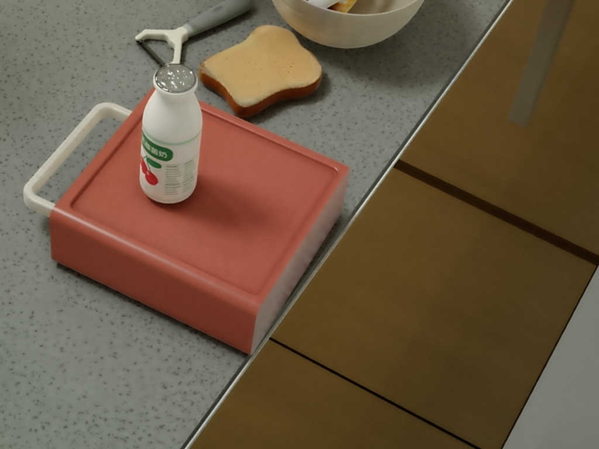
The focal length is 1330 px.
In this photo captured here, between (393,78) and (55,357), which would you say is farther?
(393,78)

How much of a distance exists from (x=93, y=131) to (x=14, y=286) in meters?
0.205

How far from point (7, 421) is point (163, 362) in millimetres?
145

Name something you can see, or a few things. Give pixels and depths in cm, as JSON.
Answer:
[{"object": "white yogurt drink bottle", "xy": [162, 134], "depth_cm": 112.2}, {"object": "brown toast slice", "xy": [264, 53], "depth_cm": 141.1}, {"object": "red drawer", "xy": [241, 200], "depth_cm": 121.2}]

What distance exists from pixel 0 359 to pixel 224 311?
202 mm

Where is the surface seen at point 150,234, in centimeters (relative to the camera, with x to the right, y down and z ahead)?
(-13.2, 0.9, 117.5)

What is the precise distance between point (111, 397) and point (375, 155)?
392 mm

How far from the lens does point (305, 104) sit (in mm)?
1401

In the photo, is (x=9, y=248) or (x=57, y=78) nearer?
(x=9, y=248)

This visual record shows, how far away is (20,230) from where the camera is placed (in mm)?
1256

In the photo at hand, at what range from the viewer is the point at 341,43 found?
4.630 feet

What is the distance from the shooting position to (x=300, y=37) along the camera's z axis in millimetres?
1466

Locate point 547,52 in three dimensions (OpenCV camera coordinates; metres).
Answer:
(0.430, -0.298, 2.301)

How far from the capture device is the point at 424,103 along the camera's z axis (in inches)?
55.99

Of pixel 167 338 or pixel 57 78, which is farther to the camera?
pixel 57 78

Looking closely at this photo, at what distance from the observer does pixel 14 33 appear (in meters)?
1.419

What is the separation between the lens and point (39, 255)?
4.067 ft

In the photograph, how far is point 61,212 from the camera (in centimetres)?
117.5
